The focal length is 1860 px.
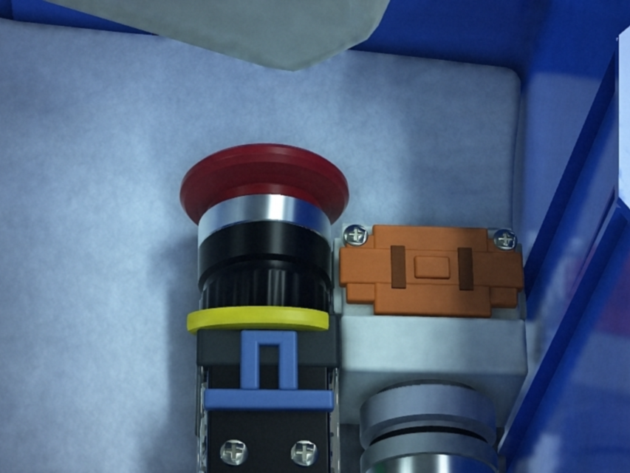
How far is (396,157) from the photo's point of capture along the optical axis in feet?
1.43

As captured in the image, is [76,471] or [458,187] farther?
[458,187]

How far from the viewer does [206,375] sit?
1.201 ft

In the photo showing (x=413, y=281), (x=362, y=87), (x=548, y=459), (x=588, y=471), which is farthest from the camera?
(x=362, y=87)

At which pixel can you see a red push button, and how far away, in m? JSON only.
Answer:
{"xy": [238, 212], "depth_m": 0.388}

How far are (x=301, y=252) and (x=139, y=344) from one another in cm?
4.6

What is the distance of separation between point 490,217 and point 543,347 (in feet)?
0.18

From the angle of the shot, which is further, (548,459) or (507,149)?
(507,149)

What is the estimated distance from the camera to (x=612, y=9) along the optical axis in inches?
13.68

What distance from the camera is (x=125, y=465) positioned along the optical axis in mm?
392

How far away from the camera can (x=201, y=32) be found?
222 mm

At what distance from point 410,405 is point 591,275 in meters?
0.06

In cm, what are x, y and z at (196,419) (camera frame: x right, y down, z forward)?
(-2.5, 3.8, 38.7)

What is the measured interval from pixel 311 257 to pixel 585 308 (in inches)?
2.74

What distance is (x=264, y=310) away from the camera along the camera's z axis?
368 mm

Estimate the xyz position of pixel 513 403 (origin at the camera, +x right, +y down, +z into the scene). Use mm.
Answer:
(42, 35, 389)

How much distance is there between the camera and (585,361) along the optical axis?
33.3cm

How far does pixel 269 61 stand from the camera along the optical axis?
0.22 m
